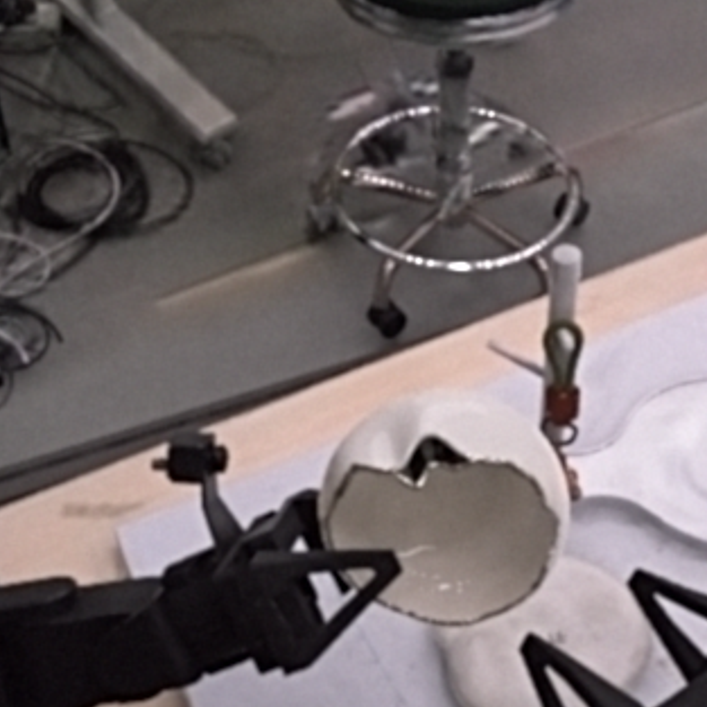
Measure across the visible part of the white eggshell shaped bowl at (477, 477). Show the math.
Real size ≈ 13.8 cm
Edges: (370, 413), (526, 599)
Size in the image = √((526 − 370)² + (599 − 413)²) = 243 px
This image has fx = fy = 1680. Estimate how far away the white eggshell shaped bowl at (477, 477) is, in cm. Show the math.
Depth = focal length × real size ÷ size in the image = 1680 × 13.8 ÷ 243 = 95.4 cm
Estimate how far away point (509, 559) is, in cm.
98.0
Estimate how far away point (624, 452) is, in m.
1.328
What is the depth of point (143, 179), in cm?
253.5
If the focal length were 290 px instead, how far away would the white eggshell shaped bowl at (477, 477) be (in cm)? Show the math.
Depth = focal length × real size ÷ size in the image = 290 × 13.8 ÷ 243 = 16.5 cm
